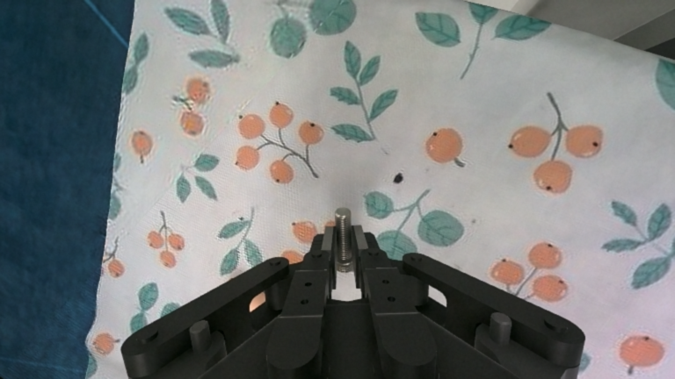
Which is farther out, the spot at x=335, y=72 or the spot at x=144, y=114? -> The spot at x=144, y=114
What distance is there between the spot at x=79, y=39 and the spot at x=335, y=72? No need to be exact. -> 26 centimetres
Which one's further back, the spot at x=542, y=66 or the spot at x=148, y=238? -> The spot at x=148, y=238
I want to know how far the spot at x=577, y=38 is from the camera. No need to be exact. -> 15 centimetres
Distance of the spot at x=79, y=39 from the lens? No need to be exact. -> 24 centimetres
